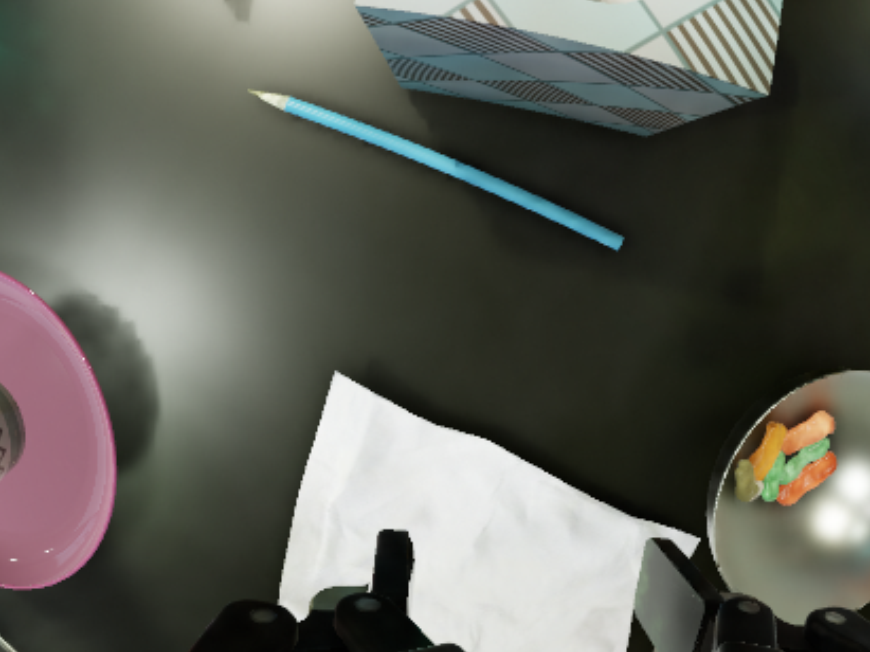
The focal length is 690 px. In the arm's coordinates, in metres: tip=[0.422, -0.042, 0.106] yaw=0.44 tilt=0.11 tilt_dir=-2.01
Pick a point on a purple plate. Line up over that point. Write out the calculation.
Purple plate: pixel (51, 399)
Spot straight below the gripper: (499, 404)
Error right in the picture ≈ -0.231 m
Error up in the picture ≈ -0.016 m
Picture right, in the arm's axes = (cos(yaw), sin(yaw)) = (cos(0.44), sin(0.44)) = (0.905, 0.426)
Picture up, in the arm's axes = (-sin(yaw), cos(yaw)) = (-0.426, 0.905)
Move = error right · picture right + error up · picture up = -0.231 · (0.905, 0.426) + (-0.016) · (-0.426, 0.905) = (-0.202, -0.113) m
Goal = tip + move = (0.422, -0.042) + (-0.202, -0.113) = (0.220, -0.155) m
Length of the move = √((-0.202)² + (-0.113)²) = 0.231 m
Lined up before the move (within 0.02 m)? 0.231 ≥ 0.02, so no
